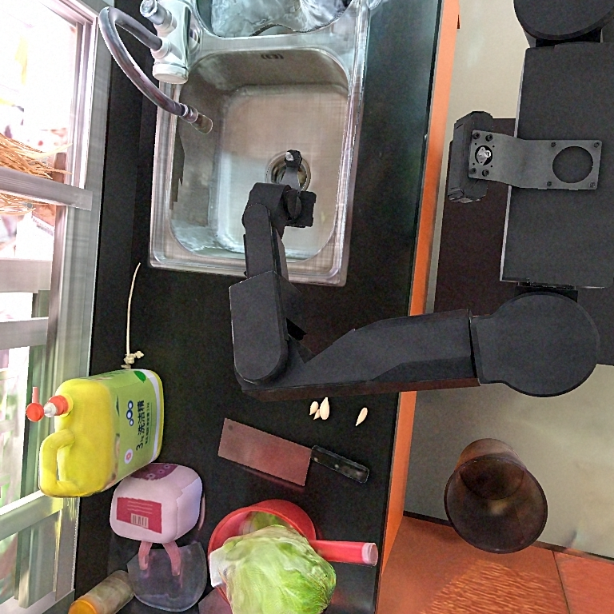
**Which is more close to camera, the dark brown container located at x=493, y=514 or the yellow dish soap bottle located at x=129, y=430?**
The yellow dish soap bottle.

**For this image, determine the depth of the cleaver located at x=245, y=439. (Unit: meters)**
1.041 m.

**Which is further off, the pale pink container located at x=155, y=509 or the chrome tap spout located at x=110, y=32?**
The pale pink container.

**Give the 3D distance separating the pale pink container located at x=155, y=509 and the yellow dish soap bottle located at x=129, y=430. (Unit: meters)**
0.167 m.

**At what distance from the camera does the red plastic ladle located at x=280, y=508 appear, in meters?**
0.944 m.

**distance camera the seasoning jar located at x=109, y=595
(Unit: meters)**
1.066 m.

